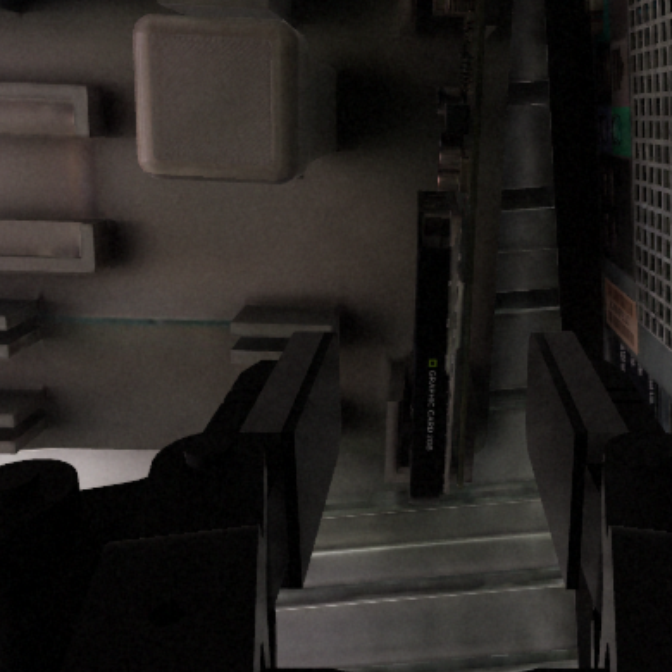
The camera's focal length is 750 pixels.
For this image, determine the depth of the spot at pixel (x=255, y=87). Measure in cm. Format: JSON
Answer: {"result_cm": 13.0}
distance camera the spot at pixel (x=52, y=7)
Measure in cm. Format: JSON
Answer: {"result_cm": 26.4}
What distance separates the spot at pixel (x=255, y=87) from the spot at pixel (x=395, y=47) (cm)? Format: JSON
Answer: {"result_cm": 14.3}
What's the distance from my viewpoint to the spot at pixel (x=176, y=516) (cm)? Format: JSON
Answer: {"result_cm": 7.6}
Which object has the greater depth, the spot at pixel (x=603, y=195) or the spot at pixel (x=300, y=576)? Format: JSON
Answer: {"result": "spot at pixel (x=603, y=195)"}
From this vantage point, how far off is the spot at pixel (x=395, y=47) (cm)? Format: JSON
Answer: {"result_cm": 25.5}
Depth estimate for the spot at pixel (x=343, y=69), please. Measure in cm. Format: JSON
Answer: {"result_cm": 25.9}
